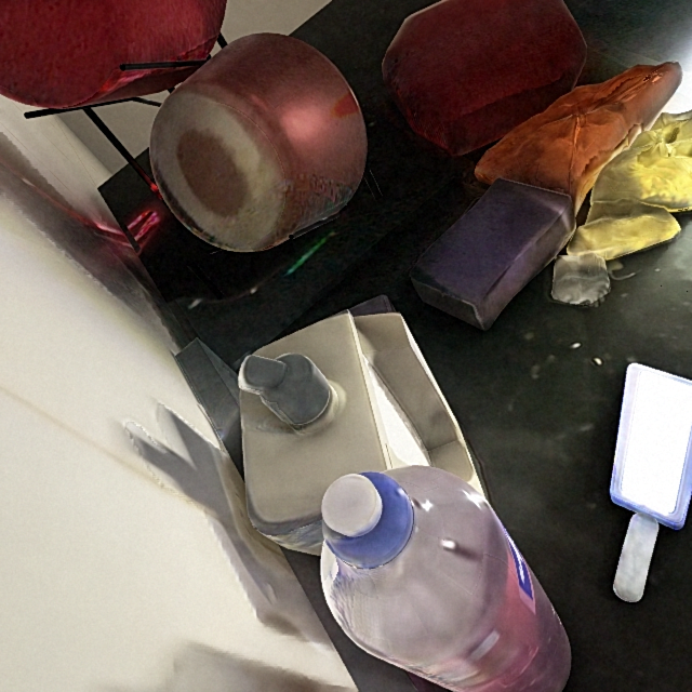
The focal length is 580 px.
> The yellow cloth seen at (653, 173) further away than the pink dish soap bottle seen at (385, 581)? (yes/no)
Yes
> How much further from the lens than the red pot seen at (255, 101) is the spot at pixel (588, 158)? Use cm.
I'd say 7.3 centimetres.
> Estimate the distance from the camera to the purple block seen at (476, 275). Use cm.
Looks like 42.8 centimetres.
